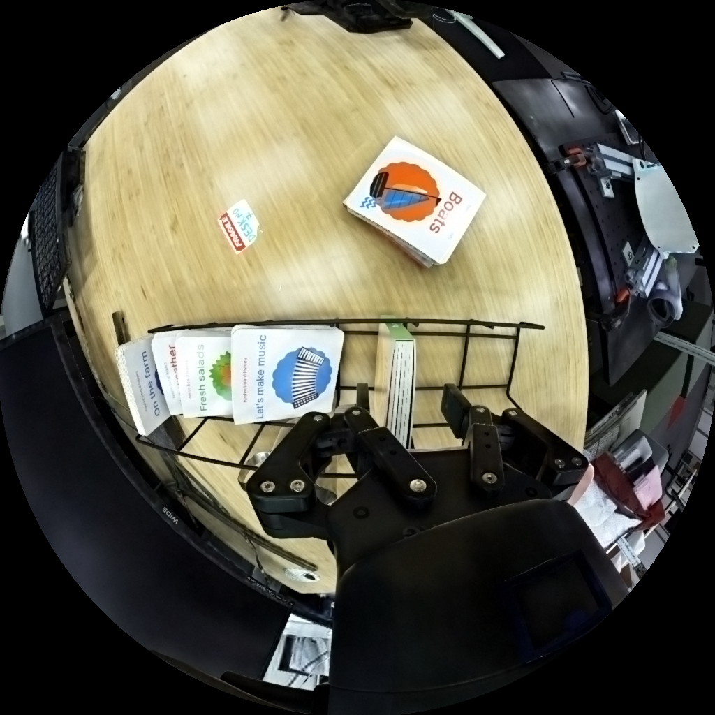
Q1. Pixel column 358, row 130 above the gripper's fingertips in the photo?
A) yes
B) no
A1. A) yes

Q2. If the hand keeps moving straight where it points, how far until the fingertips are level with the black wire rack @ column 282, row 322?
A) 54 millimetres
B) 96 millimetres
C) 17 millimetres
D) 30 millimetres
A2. D) 30 millimetres

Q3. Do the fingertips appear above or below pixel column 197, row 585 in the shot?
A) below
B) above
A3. B) above

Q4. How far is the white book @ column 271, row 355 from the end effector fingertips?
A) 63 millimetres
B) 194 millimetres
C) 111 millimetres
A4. C) 111 millimetres

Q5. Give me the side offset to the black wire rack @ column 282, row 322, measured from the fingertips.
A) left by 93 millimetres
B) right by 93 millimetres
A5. A) left by 93 millimetres

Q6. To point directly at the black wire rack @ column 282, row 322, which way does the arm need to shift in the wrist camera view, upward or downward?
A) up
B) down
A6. A) up

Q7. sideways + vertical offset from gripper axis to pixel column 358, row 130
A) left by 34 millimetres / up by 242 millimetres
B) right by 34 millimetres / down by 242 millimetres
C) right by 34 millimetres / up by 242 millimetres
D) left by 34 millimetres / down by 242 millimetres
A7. A) left by 34 millimetres / up by 242 millimetres

